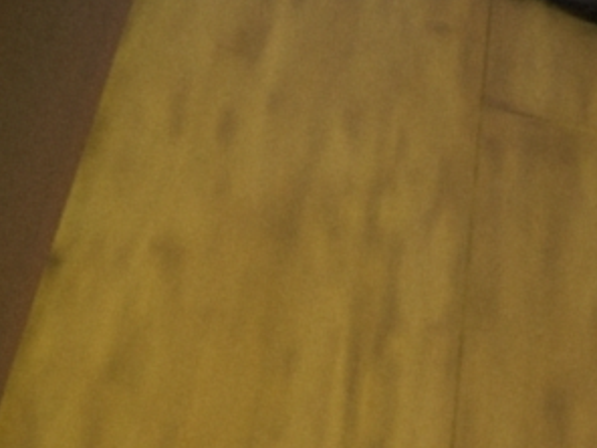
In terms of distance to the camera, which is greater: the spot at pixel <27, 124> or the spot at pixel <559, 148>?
The spot at pixel <559, 148> is farther.
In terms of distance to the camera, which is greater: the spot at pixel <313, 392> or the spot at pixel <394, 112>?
The spot at pixel <394, 112> is farther.
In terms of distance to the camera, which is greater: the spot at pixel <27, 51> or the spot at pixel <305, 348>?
The spot at pixel <305, 348> is farther.
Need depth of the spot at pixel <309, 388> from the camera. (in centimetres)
The camera is 44.9 centimeters from the spot at pixel <309, 388>.
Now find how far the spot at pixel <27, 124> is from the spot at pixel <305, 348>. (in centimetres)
It comes to 15.3 centimeters.
